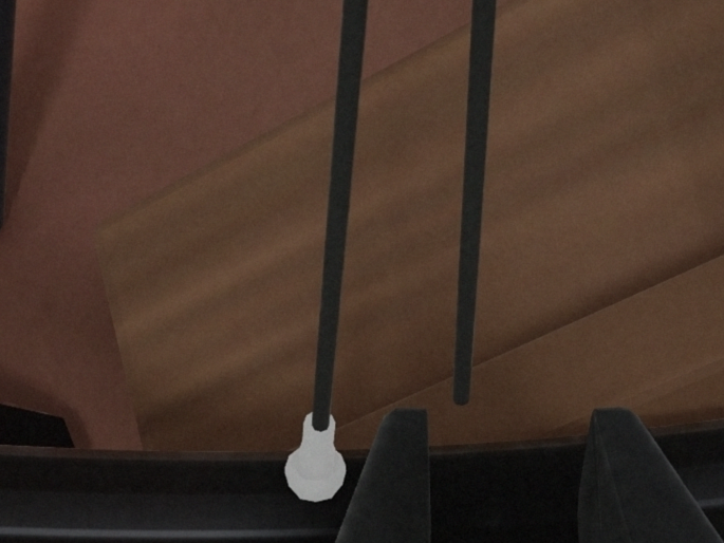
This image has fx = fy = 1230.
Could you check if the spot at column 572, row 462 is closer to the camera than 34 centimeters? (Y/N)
Y.
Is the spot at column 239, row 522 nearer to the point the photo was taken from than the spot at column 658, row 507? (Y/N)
N.
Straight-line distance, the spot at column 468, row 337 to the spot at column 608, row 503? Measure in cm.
~3.7 centimeters.
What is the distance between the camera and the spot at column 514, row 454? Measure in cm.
~14.1 centimeters.
